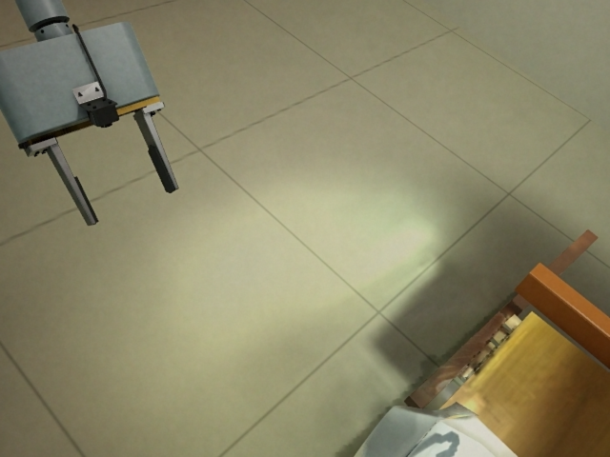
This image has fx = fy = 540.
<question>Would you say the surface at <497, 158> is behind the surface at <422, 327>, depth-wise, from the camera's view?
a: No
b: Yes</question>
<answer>b</answer>
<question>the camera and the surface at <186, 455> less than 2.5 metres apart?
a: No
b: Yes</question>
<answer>b</answer>
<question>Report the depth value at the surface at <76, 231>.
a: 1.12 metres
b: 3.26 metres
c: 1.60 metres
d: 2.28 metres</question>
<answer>c</answer>
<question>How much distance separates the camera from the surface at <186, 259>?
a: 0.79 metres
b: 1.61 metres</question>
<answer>b</answer>
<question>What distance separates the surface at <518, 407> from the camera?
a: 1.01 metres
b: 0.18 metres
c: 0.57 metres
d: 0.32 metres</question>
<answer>a</answer>
